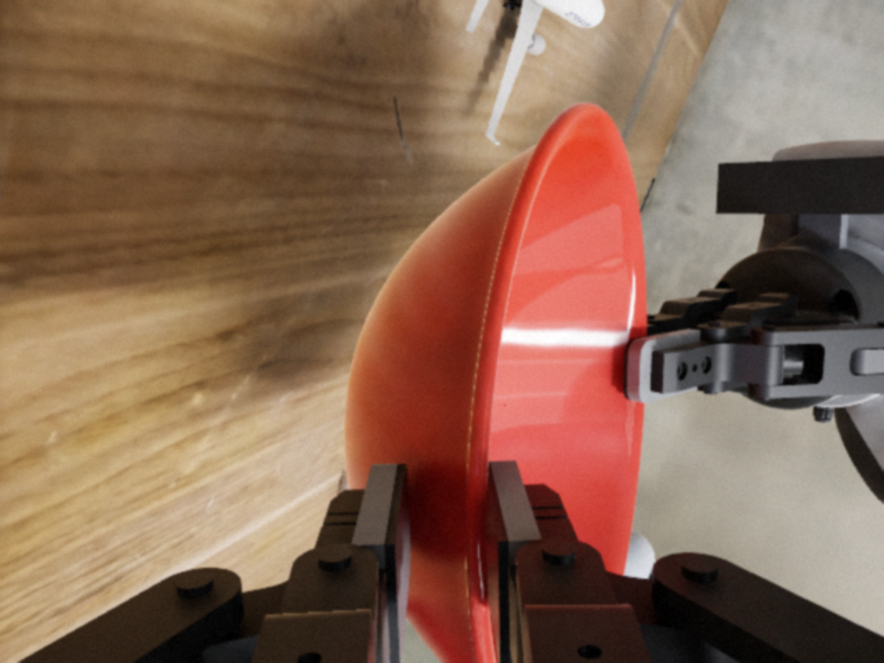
fingertips—the white toy airplane distance?
1: 14 centimeters
2: 26 centimeters
3: 50 centimeters
Answer: 2
